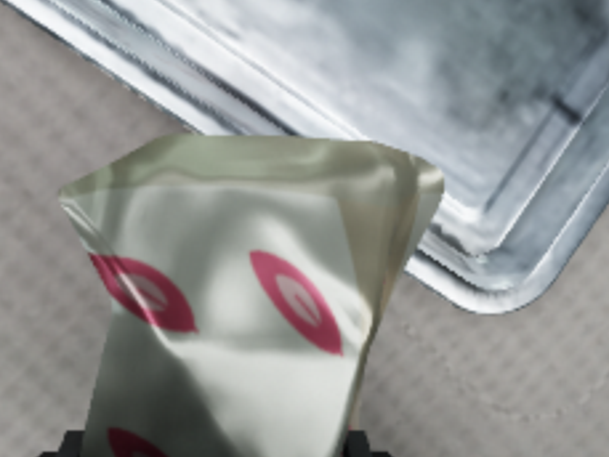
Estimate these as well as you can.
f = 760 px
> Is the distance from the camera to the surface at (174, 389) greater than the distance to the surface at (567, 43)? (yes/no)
no
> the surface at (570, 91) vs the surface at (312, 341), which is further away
the surface at (570, 91)
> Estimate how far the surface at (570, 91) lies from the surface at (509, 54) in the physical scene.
3.0 cm
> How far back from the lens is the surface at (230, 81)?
28.4 cm
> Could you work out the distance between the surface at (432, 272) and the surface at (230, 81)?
10.5 cm
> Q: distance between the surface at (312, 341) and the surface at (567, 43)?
20.9 cm
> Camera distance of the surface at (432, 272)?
29.3 cm
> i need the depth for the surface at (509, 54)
30.5 cm
